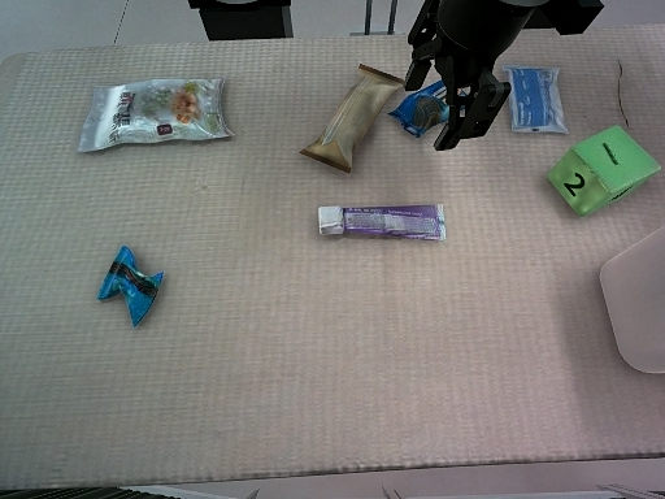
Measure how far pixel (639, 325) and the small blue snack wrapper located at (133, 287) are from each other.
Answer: ~54.6 cm.
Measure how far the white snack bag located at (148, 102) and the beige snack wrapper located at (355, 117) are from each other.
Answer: ~29.1 cm.
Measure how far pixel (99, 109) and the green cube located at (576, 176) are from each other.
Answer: ~65.4 cm.
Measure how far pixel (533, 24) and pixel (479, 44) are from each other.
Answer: ~48.3 cm.
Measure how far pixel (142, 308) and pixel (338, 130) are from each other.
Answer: ~32.8 cm.
